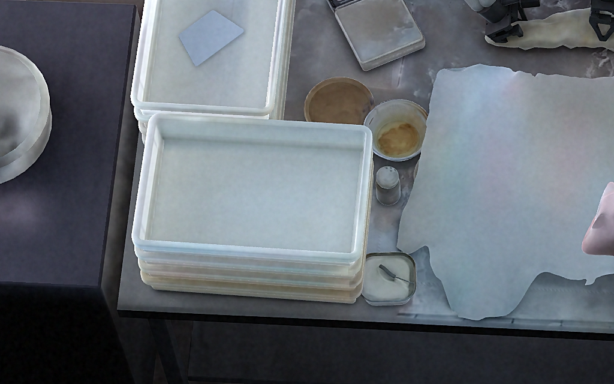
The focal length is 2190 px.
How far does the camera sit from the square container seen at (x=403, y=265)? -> 455 centimetres
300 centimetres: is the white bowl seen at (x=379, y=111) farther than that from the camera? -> yes
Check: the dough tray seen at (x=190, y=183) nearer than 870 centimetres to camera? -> yes
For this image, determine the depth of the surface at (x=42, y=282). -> 457 centimetres
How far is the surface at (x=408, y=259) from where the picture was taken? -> 456 centimetres
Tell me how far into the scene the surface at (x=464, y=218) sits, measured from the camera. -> 455 centimetres
